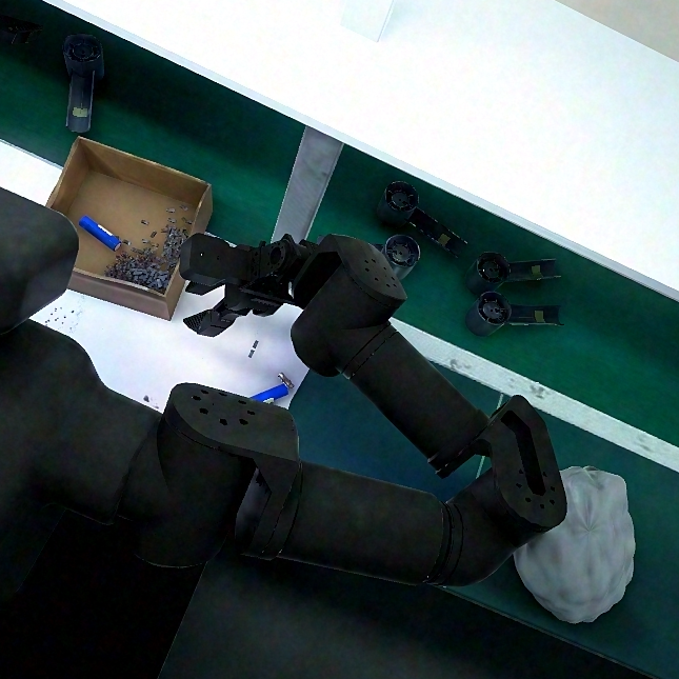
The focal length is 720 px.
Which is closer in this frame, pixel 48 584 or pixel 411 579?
pixel 411 579

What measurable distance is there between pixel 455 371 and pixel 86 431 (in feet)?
2.435

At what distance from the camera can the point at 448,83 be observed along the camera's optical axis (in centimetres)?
66.2

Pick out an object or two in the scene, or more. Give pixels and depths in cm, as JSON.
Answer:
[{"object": "cardboard box", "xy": [100, 181], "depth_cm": 117.3}]

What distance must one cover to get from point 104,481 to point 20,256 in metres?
0.185

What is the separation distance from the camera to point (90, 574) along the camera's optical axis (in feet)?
4.504

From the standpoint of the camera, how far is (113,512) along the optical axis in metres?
0.576

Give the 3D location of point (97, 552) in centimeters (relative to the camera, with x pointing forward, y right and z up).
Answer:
(138.8, -45.6, -40.0)

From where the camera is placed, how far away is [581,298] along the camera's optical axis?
1.311 meters

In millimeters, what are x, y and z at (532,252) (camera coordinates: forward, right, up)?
(1322, 357, 162)

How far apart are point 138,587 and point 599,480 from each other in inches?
34.03

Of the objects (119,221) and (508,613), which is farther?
(119,221)

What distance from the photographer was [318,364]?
0.769 metres

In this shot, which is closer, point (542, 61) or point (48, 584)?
point (542, 61)

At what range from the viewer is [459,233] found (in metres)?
1.302

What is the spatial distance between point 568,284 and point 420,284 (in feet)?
0.950

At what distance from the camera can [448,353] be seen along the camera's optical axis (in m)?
1.208

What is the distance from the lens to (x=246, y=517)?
24.65 inches
